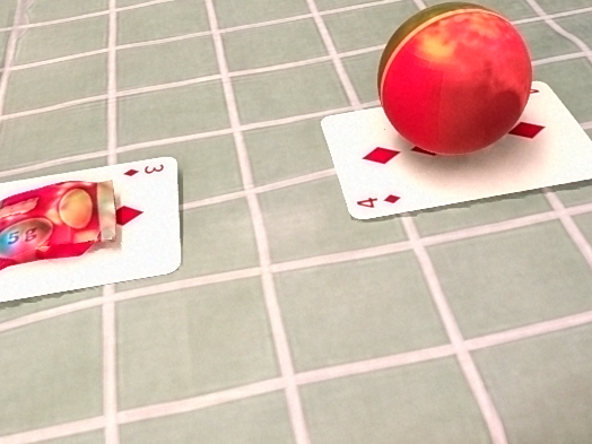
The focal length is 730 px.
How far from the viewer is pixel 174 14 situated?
1.135 feet

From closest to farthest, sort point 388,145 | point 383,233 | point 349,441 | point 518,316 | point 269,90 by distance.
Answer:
point 349,441
point 518,316
point 383,233
point 388,145
point 269,90

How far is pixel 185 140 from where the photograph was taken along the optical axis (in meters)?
0.27

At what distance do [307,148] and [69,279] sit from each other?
9.4 cm

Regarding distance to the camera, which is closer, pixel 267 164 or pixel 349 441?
pixel 349 441

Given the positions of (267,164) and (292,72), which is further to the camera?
(292,72)

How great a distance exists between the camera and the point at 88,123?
0.940 feet

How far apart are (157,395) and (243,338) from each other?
2.8cm

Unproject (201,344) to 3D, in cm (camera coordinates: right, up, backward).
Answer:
(-2.6, -3.4, -20.2)

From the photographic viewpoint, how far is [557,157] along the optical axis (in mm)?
241

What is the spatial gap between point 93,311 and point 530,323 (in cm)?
12.4

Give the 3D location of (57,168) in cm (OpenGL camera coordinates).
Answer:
(-8.8, 2.0, -26.8)

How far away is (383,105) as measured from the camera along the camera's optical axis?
0.23 meters

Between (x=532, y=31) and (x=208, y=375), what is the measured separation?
0.20 meters

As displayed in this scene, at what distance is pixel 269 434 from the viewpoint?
184mm

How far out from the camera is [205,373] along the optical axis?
19.6 centimetres

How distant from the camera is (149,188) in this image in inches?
9.74

